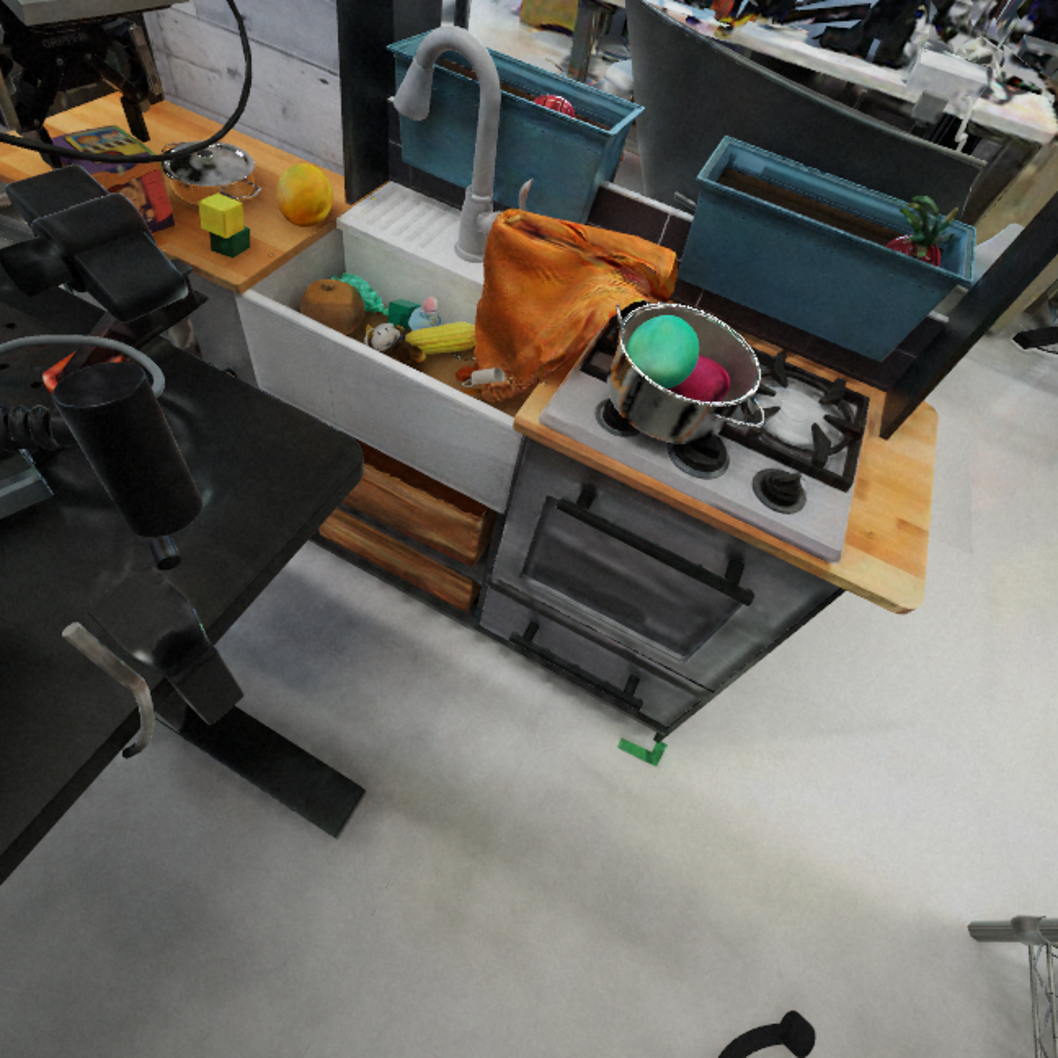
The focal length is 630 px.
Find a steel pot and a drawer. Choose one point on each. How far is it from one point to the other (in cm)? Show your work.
Steel pot: pixel (697, 418), depth: about 52.6 cm
Drawer: pixel (608, 676), depth: about 91.8 cm
Offset across the image: about 34.4 cm
Depth offset = 91.8 - 52.6 = 39.2 cm
Distance = sqrt(offset across the image^2 + depth offset^2) = sqrt(34.4^2 + 39.2^2) = 52.2 cm
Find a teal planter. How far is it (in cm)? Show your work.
Position in the image: (822, 265)
Edge pixels: (695, 209), (942, 300)
Size in the image = sqrt((942 - 695)^2 + (300 - 209)^2) = 263 px
True size: about 24.4 cm
Distance from the camera = focal length * true size / size in the image = 630 * 24.4 / 263 = 58.4 cm
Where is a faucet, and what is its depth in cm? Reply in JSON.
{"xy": [415, 79], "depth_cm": 63.0}
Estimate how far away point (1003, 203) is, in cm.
161.9
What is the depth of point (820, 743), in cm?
104.0
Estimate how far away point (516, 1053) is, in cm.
75.4
